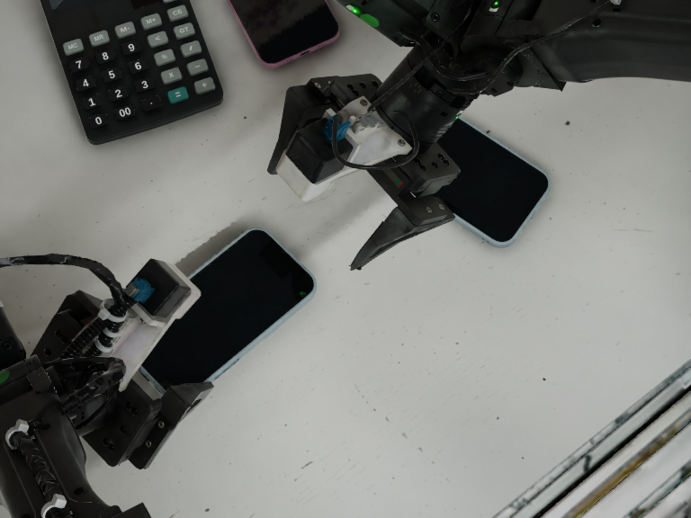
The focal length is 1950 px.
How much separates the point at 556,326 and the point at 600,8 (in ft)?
1.192

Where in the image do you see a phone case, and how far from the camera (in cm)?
(264, 334), 145.7 cm

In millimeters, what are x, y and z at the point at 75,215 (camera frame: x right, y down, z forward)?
(-212, -34, 1528)

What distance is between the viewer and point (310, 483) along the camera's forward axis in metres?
1.464

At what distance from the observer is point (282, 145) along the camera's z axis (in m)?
1.417

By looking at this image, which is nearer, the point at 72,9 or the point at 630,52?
the point at 630,52

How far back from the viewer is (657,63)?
1203 millimetres

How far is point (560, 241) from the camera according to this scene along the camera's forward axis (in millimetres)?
1533

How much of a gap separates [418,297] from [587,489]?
197 mm

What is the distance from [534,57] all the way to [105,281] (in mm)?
319

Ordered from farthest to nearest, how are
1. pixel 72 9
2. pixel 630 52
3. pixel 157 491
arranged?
pixel 72 9
pixel 157 491
pixel 630 52

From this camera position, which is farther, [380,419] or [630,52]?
[380,419]

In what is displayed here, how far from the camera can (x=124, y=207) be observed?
1531 mm

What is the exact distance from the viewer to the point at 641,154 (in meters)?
1.560

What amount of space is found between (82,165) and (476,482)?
39.9cm

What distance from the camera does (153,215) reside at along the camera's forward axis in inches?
60.23

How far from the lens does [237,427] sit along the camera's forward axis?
147.6cm

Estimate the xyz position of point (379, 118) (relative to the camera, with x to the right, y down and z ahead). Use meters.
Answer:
(0.023, -0.096, 1.330)
